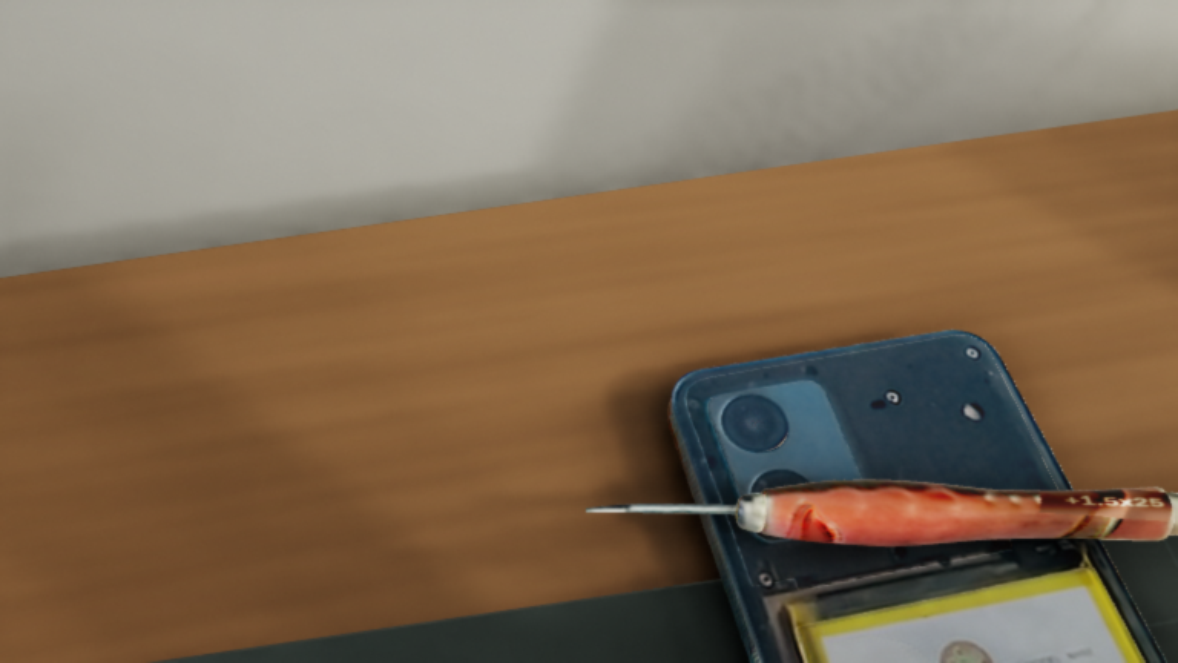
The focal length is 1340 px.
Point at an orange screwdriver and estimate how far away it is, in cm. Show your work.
Pixel: (799, 507)
Endpoints: (881, 480), (881, 545)
Apparent size = 545 - 480 = 65 px
Real size: about 1.2 cm
Distance = focal length * real size / apparent size = 1340 * 1.2 / 65 = 24.7 cm
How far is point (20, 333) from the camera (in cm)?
27.8
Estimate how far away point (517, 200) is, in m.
0.446
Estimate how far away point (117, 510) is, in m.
0.257
